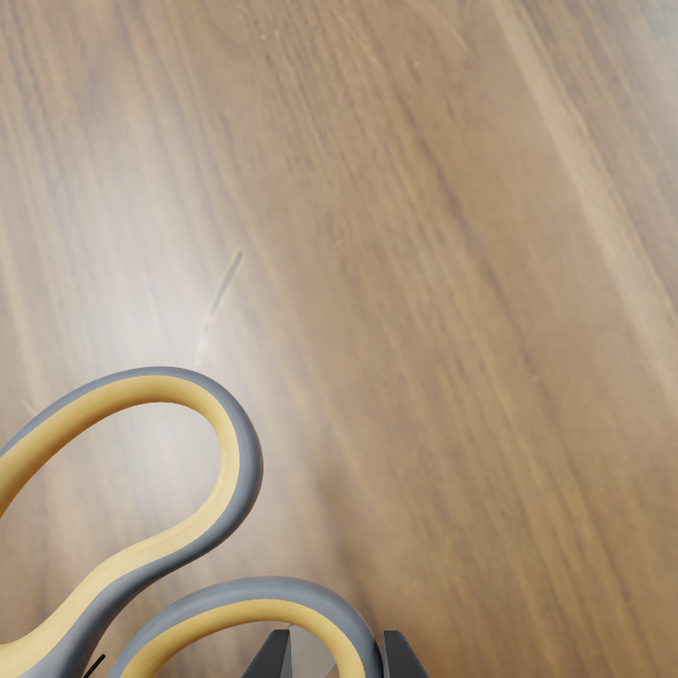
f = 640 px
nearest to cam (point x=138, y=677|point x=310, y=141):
point x=138, y=677
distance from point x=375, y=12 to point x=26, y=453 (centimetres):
18.1
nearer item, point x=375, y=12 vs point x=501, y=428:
point x=501, y=428
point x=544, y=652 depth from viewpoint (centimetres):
16.1
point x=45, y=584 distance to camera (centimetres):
17.0
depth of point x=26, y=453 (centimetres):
11.5
